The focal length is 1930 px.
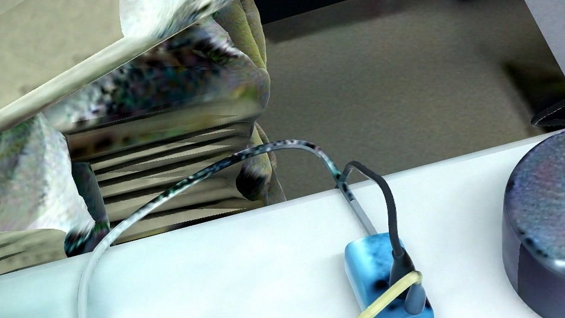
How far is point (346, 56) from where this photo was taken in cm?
162.8

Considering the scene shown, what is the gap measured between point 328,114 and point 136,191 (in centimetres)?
45.4

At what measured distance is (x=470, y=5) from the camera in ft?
5.471

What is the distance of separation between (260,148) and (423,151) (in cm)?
47.4

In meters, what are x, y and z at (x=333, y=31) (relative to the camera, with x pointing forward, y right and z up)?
(1.653, 0.043, 0.110)

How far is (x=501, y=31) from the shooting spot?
1.641m

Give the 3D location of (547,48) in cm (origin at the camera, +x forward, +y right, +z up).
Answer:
(162.1, 22.3, 9.3)

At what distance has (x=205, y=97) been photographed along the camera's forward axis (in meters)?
1.065

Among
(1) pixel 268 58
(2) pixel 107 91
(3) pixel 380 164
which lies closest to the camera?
(2) pixel 107 91

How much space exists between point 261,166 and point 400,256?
8.88 inches

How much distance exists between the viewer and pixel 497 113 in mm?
1566

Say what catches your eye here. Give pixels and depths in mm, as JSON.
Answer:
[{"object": "heaped bags", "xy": [177, 57], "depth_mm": 1070}, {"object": "grey cable", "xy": [371, 228], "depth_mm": 1032}]

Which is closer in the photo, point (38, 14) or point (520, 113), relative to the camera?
point (38, 14)

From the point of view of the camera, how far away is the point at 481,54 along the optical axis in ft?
5.315

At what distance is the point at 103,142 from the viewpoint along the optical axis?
1071 mm

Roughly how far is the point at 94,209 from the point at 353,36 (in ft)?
2.001

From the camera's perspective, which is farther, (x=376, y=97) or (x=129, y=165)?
(x=376, y=97)

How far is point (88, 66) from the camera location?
3.261 ft
